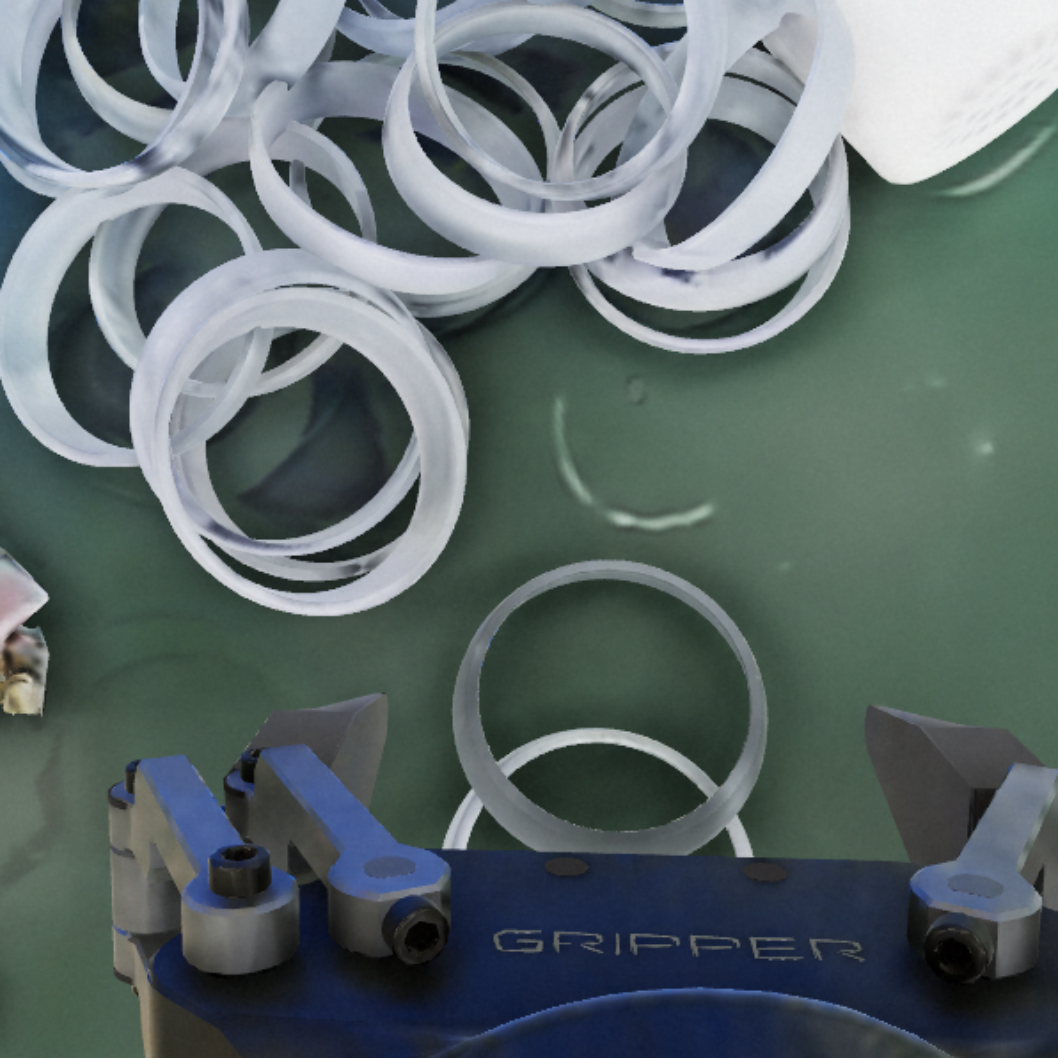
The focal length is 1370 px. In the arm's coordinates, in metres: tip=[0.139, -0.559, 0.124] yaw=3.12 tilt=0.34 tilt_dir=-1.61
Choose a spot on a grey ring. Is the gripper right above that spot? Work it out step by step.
Grey ring: pixel (542, 826)
Spot straight below the gripper: (609, 710)
Error right in the picture: about -0.014 m
Error up in the picture: about -0.022 m
Picture right, in the arm's axes = (cos(yaw), sin(yaw)) = (cos(3.12), sin(3.12)) = (-1.000, 0.022)
Picture up, in the arm's axes = (-sin(yaw), cos(yaw)) = (-0.022, -1.000)
Move = error right * picture right + error up * picture up = -0.014 * (-1.000, 0.022) + (-0.022) * (-0.022, -1.000) = (0.014, 0.022) m
Goal = tip + move = (0.139, -0.559) + (0.014, 0.022) = (0.153, -0.537) m
Distance to move = sqrt(0.014^2 + 0.022^2) = 0.026 m
Lined up (within 0.02 m)? 0.026 >= 0.02, so no
